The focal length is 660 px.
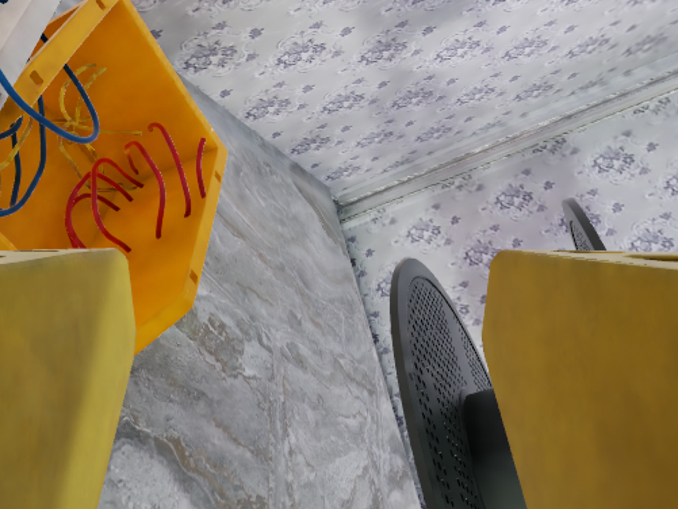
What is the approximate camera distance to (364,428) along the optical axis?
70.9 cm

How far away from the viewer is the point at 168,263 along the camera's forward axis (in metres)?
0.322

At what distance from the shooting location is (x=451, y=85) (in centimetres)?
74.8

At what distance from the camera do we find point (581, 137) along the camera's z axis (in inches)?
35.19

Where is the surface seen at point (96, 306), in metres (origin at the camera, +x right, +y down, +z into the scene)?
(-0.026, 0.006, 0.068)

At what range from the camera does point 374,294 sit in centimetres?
95.1

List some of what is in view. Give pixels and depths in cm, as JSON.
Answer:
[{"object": "red cable", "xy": [102, 229], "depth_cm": 32.2}]

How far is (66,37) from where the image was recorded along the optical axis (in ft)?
0.914

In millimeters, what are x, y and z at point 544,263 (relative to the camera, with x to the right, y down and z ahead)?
(20, 1, 67)

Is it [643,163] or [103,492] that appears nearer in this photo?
[103,492]

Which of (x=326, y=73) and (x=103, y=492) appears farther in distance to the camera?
(x=326, y=73)

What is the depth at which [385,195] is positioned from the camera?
3.051ft

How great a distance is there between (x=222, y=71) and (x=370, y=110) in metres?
0.207

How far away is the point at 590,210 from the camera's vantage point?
875 millimetres

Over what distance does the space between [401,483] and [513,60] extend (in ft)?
1.596

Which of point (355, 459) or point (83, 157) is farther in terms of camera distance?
point (355, 459)

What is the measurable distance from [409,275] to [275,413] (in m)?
0.304

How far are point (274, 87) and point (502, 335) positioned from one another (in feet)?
1.962
